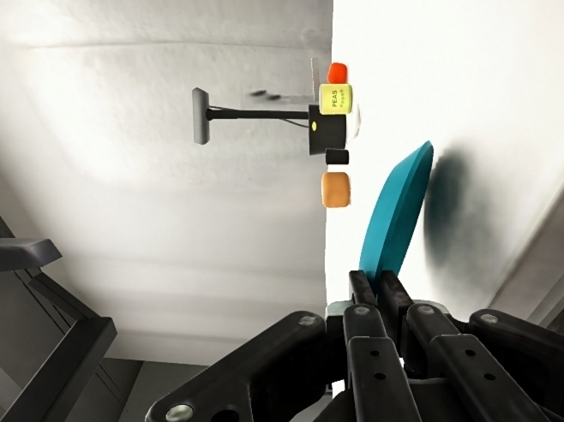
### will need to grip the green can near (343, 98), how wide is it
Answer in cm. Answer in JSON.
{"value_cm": 5.1}

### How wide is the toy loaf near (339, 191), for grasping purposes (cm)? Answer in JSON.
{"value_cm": 4.8}

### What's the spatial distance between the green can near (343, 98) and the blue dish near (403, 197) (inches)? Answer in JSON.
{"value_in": 18.0}

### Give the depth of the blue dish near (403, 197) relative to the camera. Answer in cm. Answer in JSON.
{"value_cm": 14.9}

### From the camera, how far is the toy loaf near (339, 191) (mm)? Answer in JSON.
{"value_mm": 610}

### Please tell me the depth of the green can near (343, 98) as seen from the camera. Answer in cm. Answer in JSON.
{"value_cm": 56.8}

